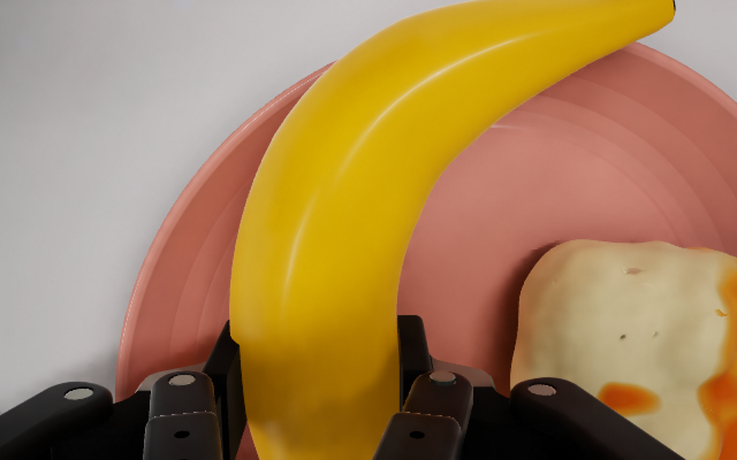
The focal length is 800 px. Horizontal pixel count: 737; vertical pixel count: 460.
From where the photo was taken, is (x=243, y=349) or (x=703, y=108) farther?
(x=703, y=108)

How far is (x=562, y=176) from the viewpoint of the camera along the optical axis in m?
0.226

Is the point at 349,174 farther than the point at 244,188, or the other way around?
the point at 244,188

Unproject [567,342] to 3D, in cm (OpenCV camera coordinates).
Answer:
(4.7, 2.7, 19.0)

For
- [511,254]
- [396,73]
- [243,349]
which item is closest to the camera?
[396,73]

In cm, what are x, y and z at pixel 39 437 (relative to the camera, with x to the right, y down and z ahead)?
(-5.6, 3.6, 13.7)

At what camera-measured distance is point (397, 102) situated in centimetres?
15.8

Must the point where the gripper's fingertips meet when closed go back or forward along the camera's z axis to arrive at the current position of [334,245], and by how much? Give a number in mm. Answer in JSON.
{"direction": "back", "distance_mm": 40}

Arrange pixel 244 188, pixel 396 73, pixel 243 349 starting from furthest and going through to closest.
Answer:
1. pixel 244 188
2. pixel 243 349
3. pixel 396 73

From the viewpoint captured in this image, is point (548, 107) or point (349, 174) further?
point (548, 107)

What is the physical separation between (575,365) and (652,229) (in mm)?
64

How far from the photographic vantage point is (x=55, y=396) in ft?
0.489

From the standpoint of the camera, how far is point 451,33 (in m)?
0.159

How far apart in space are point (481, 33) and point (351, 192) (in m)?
0.041

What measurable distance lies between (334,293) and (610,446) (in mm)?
64

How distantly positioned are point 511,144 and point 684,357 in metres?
0.074

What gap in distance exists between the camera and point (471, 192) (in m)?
0.224

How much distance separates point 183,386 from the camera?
153 millimetres

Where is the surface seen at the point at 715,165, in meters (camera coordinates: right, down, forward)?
(0.096, -0.018, 0.220)

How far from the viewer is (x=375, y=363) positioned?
0.580 feet

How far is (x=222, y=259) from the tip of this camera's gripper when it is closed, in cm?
3.8

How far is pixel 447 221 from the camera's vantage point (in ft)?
0.737

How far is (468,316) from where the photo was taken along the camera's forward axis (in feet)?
0.761

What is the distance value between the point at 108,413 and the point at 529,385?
0.080m

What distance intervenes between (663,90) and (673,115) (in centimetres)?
1.0

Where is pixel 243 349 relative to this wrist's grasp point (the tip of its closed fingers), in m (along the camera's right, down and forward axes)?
(-0.017, -0.005, -0.025)

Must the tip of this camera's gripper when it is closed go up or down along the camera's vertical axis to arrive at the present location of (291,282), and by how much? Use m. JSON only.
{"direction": "up", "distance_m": 0.021}
